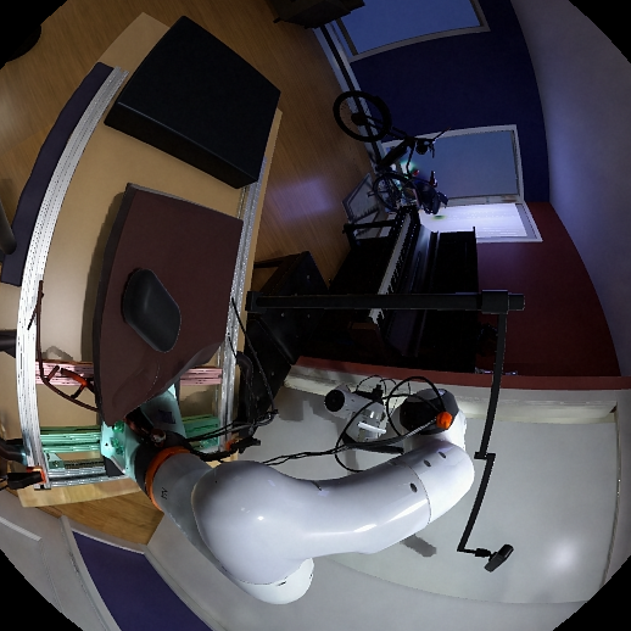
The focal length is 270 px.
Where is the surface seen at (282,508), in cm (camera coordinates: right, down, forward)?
(-3.0, 16.9, 19.8)

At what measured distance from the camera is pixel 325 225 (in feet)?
8.017

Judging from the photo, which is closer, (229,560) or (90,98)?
(229,560)

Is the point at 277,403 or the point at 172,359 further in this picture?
the point at 277,403

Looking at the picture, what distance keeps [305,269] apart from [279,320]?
315mm

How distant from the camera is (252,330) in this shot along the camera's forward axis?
1.107m

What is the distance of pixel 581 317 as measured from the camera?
1417mm

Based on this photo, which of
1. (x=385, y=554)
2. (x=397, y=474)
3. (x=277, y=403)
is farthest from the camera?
(x=277, y=403)

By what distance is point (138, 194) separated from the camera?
0.294 metres

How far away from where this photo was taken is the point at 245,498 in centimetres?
19.0

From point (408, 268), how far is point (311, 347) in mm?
913

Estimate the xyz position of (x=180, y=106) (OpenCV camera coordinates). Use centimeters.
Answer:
(-28.0, -42.9, 40.2)

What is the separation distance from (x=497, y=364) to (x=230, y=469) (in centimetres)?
46.9

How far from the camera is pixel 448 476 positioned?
0.884 ft

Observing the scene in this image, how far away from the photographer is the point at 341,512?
0.230 m

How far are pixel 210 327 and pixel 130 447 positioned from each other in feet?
0.882

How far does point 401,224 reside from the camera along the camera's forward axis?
6.554 feet
